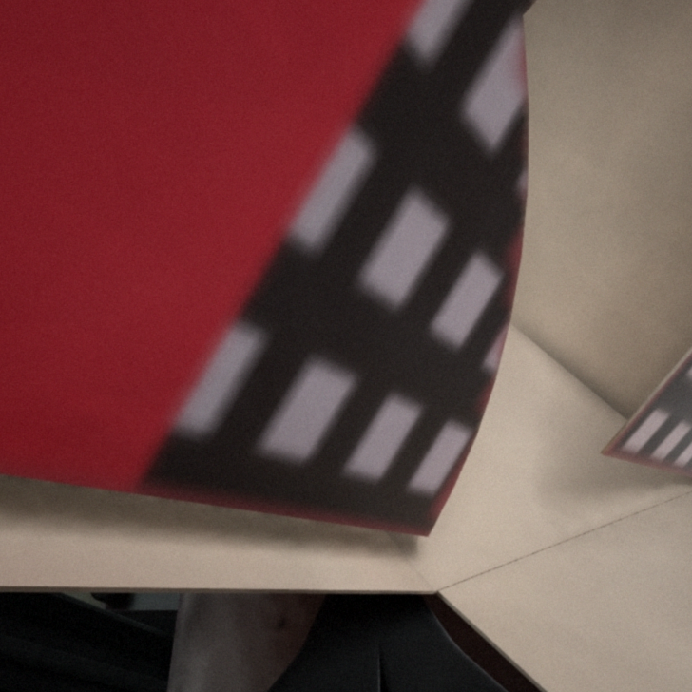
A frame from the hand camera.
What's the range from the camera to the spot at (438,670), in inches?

It's roughly 3in from the lens.

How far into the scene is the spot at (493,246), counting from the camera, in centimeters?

Maybe 7cm.

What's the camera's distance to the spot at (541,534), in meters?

It's 0.10m away.

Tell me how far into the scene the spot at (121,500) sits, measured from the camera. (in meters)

Its depth is about 0.05m.

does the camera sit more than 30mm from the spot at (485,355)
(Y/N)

Y

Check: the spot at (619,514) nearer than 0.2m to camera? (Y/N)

Y

